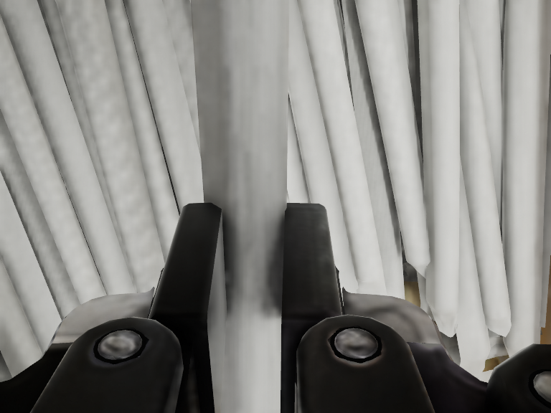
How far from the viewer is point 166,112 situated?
199 millimetres

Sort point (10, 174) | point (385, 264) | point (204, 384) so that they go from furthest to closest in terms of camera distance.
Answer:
1. point (385, 264)
2. point (10, 174)
3. point (204, 384)

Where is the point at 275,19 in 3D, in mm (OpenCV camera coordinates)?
(0, -27, 74)

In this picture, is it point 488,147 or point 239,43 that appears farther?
point 488,147

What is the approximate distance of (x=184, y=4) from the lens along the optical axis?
0.614 ft

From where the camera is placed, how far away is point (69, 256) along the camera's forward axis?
0.204 meters

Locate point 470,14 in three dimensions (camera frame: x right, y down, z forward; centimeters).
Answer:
(7.0, -6.9, 18.6)

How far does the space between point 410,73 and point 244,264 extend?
13.2 centimetres

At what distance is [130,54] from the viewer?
18.9cm

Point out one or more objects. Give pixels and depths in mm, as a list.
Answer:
- wrapped straw (404, 134): 196 mm

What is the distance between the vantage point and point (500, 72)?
19.5 centimetres

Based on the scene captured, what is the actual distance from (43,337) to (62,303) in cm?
1.5

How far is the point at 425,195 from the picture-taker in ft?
0.693

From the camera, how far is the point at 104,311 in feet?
0.222

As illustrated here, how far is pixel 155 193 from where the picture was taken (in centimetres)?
21.0

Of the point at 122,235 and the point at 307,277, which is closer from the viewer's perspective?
the point at 307,277

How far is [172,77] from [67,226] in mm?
70

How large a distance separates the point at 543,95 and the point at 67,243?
7.44 inches
